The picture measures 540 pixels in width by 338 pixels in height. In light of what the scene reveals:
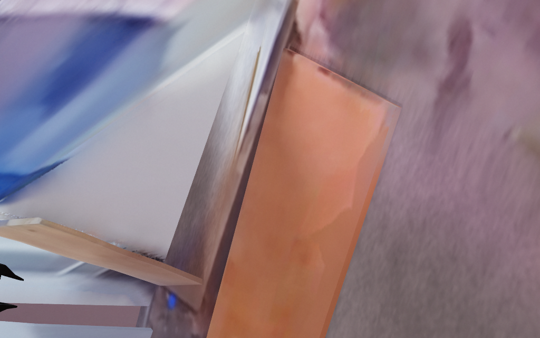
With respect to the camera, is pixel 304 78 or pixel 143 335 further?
pixel 143 335

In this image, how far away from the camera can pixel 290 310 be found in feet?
14.781

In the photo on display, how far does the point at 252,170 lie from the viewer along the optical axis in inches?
182.67

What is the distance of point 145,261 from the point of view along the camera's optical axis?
184.63 inches

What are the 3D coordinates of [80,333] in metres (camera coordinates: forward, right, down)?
(4.851, -0.432, 0.374)

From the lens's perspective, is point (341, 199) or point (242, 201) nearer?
point (341, 199)

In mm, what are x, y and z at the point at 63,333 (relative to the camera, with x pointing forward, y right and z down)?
(4826, -469, 372)

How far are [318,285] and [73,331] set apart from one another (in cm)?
69.3

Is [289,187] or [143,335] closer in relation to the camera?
[289,187]

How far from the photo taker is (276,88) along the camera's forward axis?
458.5 cm

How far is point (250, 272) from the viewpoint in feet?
15.182

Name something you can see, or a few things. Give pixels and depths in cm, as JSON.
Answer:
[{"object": "orange board", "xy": [305, 158], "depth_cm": 449.0}]

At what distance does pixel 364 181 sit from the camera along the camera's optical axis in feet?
14.190

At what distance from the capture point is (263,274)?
4.588 m

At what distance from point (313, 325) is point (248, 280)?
25.4 cm

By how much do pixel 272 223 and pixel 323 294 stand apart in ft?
0.775

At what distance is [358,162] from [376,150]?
0.201 feet

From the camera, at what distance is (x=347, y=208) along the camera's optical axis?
4365mm
